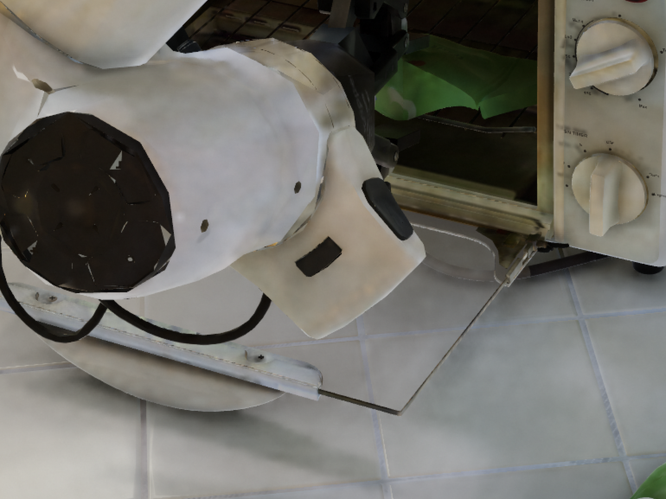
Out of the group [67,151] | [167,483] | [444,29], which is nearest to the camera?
[67,151]

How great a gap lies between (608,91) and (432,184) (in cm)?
13.2

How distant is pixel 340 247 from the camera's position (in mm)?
925

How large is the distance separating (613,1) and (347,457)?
24.9 cm

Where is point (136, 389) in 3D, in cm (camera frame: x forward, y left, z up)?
(103.3, 9.6, -6.8)

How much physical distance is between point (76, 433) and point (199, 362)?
2.78 inches

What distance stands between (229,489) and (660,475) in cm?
19.7

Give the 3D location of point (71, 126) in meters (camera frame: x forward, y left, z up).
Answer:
(0.761, 0.094, 0.044)

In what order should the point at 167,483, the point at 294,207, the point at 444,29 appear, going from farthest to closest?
the point at 444,29 → the point at 167,483 → the point at 294,207

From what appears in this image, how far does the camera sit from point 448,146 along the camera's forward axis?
3.759 feet

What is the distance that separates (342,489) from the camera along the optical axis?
97.2 cm

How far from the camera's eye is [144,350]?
1.02 meters

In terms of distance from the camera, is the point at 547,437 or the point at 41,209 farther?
the point at 547,437

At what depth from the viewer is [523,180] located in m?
1.11

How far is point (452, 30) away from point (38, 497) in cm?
42.2

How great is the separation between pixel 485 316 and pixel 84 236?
1.153 ft

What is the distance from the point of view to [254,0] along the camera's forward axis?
1.25 m

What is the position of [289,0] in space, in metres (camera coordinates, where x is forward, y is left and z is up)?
(1.295, 0.027, 0.153)

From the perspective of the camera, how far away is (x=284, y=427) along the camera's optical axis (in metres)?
1.01

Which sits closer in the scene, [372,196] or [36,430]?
[372,196]

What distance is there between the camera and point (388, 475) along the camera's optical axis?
0.98m

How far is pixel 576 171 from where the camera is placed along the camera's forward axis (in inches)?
41.53

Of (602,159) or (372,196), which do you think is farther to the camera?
(602,159)
